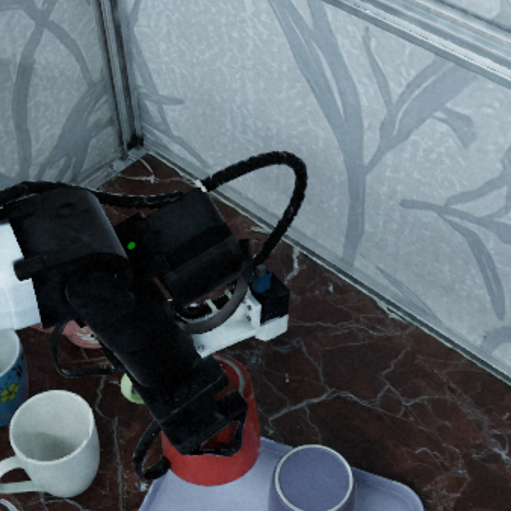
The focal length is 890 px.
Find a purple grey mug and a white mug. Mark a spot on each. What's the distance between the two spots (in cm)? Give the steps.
Purple grey mug: at (318, 487), depth ≈ 82.6 cm
White mug: at (61, 425), depth ≈ 92.7 cm
Offset in the image plane ≈ 26.0 cm
Depth offset = 92.7 − 82.6 = 10.1 cm
Distance = √(offset in the image plane² + depth offset²) = √(26.0² + 10.1²) = 27.9 cm
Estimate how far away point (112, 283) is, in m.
0.58
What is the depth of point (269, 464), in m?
0.94
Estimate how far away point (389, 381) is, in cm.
99.8
